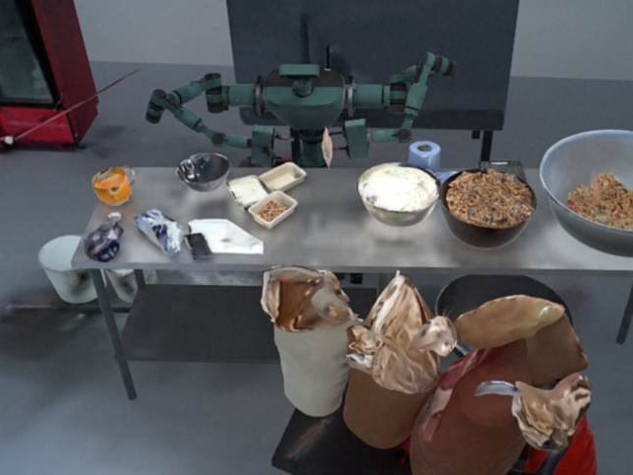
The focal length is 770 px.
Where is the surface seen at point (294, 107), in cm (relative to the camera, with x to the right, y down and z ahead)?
(-9.1, -52.9, 314.9)

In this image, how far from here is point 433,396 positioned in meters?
2.363

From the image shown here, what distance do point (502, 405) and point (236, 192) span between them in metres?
1.439

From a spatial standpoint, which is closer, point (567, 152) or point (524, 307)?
point (524, 307)

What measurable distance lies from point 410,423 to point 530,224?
36.45 inches

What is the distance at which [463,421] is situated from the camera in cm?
211.2

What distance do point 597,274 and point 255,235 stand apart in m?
1.265

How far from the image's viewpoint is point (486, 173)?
2950 mm

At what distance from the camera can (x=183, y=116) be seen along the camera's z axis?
2.958 meters

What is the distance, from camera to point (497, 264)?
9.158ft

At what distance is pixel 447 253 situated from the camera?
2.848m

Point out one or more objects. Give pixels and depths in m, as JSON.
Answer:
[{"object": "white flour sack", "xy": [309, 368], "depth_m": 2.530}, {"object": "blue paper roll", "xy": [416, 154], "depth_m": 3.050}, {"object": "empty beige tray", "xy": [291, 171], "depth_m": 3.280}, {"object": "large steel bowl", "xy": [629, 162], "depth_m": 3.044}, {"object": "brown paper sack", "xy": [526, 335], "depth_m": 2.149}]

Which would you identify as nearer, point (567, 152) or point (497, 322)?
point (497, 322)

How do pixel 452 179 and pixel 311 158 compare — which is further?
pixel 311 158

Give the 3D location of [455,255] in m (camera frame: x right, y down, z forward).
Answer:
(0.509, 0.067, 2.838)

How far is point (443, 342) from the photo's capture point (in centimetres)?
211.0

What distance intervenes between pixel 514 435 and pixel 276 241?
47.08 inches

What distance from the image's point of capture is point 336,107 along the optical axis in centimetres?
316.5
